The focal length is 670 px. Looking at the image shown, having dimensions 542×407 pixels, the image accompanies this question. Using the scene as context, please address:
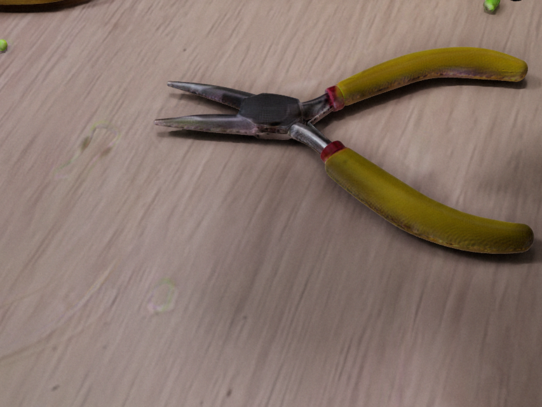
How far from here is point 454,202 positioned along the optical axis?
0.204m

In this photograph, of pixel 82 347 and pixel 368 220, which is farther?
pixel 368 220

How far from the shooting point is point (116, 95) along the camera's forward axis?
22.9cm

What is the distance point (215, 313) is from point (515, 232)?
0.285 ft

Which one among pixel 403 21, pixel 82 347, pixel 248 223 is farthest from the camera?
pixel 403 21

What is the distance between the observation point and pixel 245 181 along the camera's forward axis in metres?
0.209

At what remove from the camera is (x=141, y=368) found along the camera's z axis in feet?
0.580

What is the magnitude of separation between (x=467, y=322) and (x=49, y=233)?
0.405 ft

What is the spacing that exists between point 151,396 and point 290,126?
91 mm

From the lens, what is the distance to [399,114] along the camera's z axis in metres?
0.223

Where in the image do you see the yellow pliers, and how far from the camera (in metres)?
[470,62], 0.224 metres

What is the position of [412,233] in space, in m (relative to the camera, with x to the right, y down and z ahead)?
(0.041, 0.009, 0.193)

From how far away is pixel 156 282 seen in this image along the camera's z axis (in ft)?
0.624

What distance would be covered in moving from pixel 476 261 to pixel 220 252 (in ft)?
0.243

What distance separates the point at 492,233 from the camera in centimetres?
18.6

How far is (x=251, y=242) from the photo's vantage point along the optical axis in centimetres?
19.7

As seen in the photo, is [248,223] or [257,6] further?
[257,6]

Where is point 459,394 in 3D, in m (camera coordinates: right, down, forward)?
(0.049, 0.049, 0.172)
